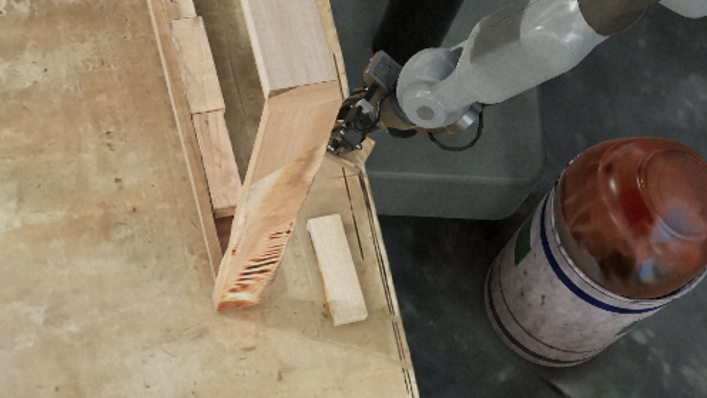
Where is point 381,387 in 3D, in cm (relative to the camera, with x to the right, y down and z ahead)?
(3.9, 26.3, 179.0)

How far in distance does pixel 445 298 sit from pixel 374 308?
0.88 metres

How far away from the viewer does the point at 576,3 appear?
4.598 ft

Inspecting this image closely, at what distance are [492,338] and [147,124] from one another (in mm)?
1074

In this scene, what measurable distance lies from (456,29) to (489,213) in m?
0.39

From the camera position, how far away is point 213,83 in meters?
1.87

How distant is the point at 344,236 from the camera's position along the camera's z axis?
1.84m

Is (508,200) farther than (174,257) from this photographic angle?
Yes

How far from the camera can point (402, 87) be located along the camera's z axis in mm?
1570

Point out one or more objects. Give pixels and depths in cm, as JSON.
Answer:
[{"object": "light wood block", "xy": [342, 291], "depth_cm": 180.8}, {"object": "orange-brown rounded container", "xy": [637, 197], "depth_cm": 214.2}]

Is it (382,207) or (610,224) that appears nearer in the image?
(610,224)

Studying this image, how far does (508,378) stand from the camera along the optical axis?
265.0cm

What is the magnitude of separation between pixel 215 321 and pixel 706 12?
0.80 meters

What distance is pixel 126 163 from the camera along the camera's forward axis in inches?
72.70

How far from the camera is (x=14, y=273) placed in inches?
68.96

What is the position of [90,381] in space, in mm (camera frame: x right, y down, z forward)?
(-356, 247, 1714)

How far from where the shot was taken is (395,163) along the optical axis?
249.7 centimetres
